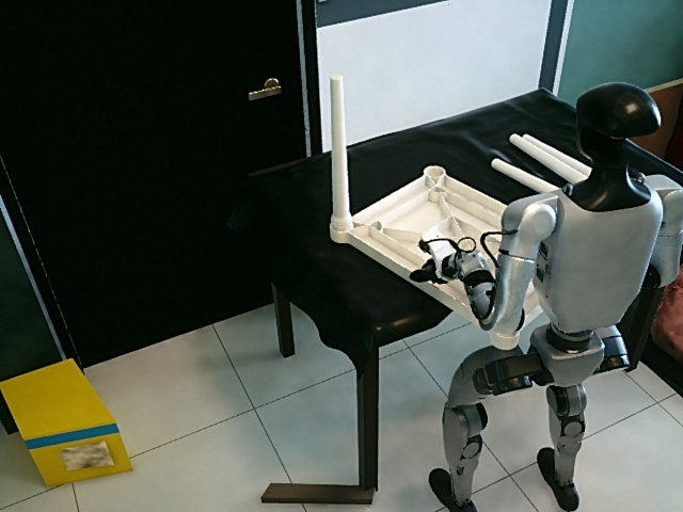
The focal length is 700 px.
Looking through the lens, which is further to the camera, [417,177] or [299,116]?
[299,116]

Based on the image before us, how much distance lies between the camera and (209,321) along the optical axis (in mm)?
2615

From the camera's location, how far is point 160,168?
2165mm

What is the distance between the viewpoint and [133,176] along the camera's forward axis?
84.27 inches

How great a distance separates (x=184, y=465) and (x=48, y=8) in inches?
53.22

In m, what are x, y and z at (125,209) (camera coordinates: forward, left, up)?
(2.191, 0.674, 0.145)

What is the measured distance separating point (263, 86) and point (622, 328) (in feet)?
5.019

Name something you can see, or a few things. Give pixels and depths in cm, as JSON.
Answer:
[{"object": "black table cover", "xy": [319, 269], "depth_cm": 170.8}, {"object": "white table leg", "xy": [338, 177], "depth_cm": 166.9}, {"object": "yellow carton", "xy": [58, 425], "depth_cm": 198.5}, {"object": "dark brown bar", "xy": [317, 492], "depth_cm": 203.8}]

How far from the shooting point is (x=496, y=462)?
2.134 m

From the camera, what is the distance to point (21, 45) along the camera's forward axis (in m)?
1.792

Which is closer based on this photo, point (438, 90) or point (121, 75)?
point (121, 75)

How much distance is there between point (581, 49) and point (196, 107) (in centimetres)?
136.7

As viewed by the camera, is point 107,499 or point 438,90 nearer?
point 107,499

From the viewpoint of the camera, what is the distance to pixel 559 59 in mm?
2466

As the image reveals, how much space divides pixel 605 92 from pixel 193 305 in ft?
5.695

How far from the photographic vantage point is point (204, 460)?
217.0 cm

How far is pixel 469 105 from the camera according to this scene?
7.861 ft

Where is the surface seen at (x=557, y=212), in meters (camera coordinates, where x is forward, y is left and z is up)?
(1.269, -0.390, 0.078)
